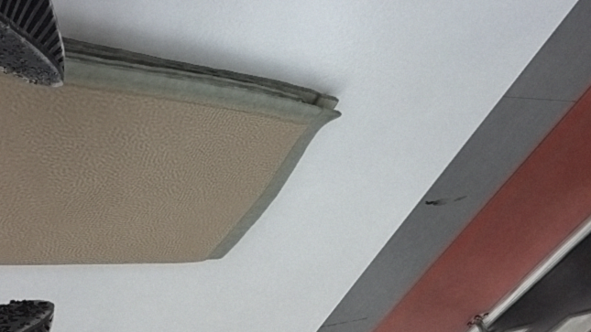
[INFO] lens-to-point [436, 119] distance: 48.6 centimeters
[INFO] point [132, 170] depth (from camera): 37.9 centimeters
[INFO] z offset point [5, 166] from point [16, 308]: 16.1 centimeters
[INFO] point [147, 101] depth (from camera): 34.5 centimeters
